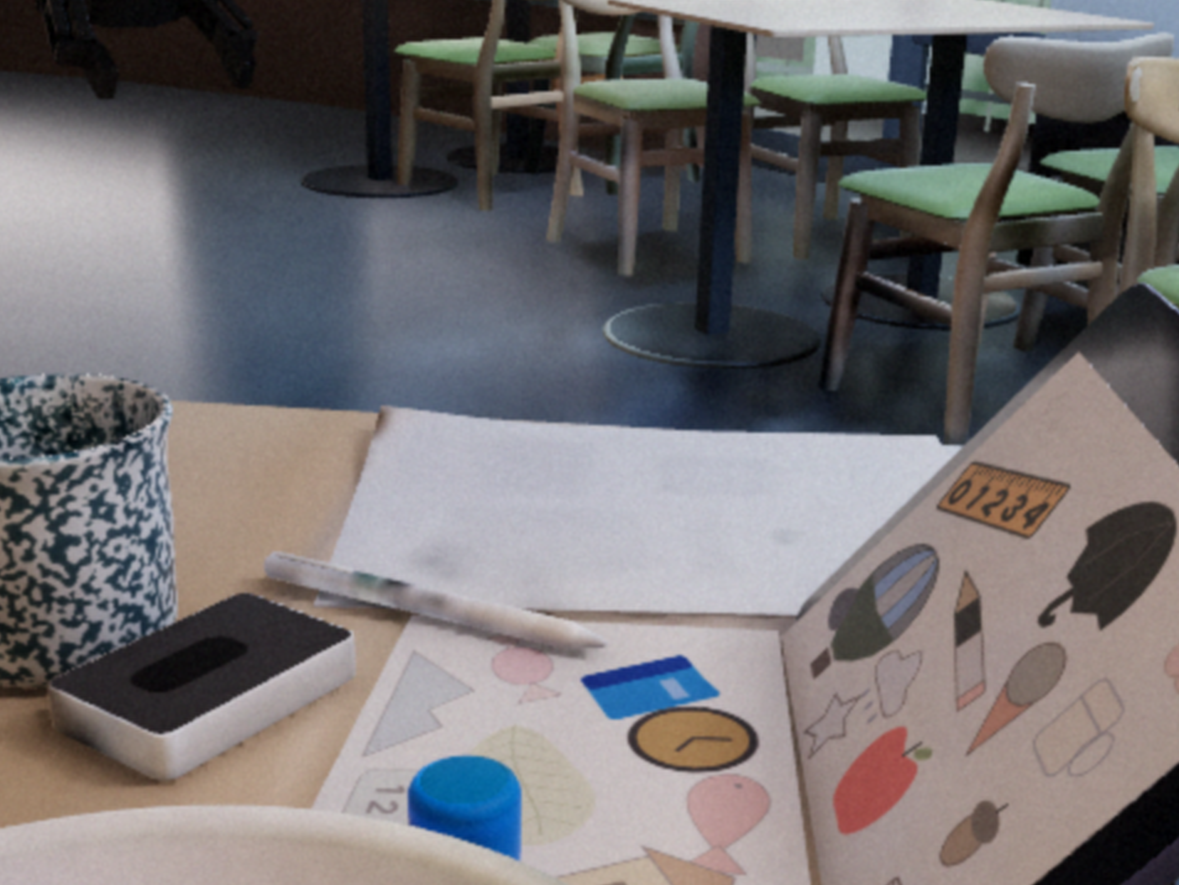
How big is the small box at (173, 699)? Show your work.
Physical size ~ 9.4 cm
Endpoints: (80, 743), (335, 625)
Size in the image = sqrt((335 - 80)**2 + (743 - 625)**2) = 281 px
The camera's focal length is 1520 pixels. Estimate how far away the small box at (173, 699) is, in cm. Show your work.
Distance = focal length * physical size / size in the image = 1520 * 9.4 / 281 = 50.8 cm
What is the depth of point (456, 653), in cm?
56.2
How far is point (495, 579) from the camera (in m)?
0.620
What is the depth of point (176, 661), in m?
0.517
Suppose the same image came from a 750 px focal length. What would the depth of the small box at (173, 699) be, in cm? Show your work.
Distance = focal length * physical size / size in the image = 750 * 9.4 / 281 = 25.1 cm
